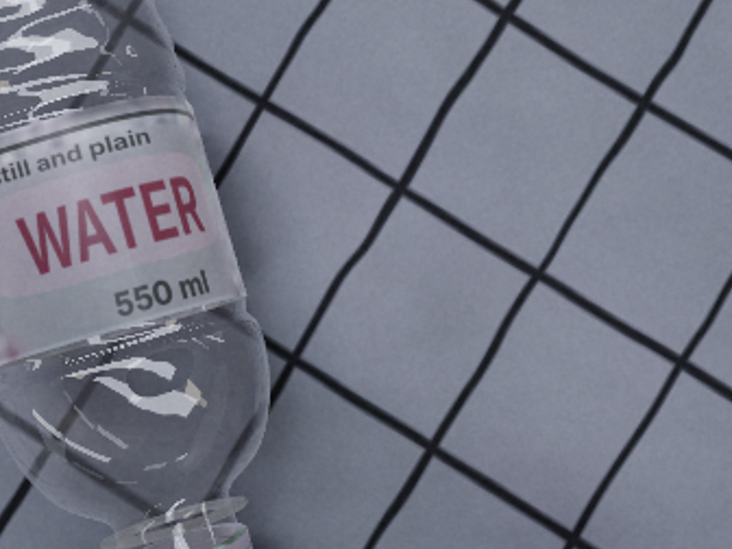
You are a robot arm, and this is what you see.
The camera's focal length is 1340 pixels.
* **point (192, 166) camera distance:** 276 millimetres.
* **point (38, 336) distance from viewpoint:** 262 millimetres.
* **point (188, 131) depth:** 279 millimetres.
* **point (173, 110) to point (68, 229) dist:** 34 millimetres.
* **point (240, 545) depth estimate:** 282 millimetres.
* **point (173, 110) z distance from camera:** 275 millimetres.
